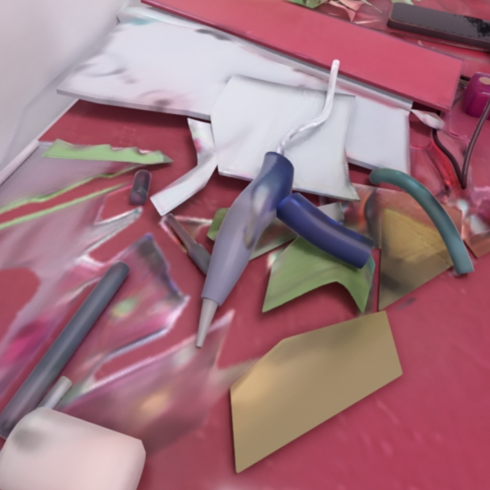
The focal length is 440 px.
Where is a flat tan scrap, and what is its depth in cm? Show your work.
Pixel: (321, 380)
Edge pixels: (280, 341), (327, 419)
Span in pixels = √((327 - 280)² + (419 - 341)²) = 91 px
Real span ≈ 5.4 cm
Depth = focal length · real span / span in pixels = 440 · 5.4 / 91 = 26.1 cm
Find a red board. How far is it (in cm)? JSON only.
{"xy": [208, 2], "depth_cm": 59.4}
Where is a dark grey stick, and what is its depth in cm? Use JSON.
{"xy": [41, 382], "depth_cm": 25.9}
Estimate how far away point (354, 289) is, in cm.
31.5
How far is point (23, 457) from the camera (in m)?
0.210
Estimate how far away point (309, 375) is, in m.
0.281
